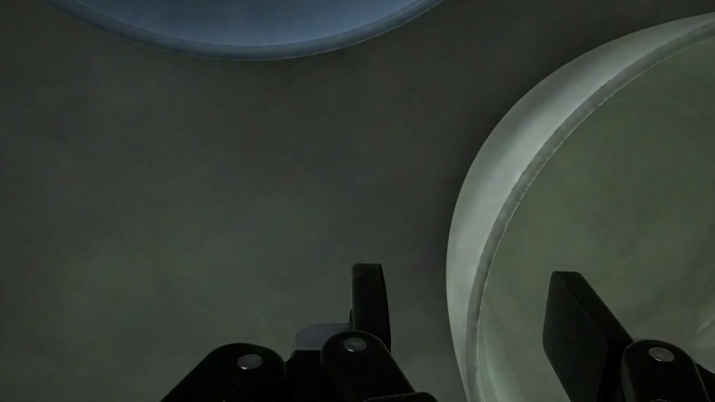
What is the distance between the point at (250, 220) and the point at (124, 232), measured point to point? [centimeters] 4.2 cm
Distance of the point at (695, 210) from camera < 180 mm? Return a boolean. False
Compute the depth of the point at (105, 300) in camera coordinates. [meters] 0.234 m
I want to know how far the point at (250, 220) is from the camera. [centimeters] 23.3 cm
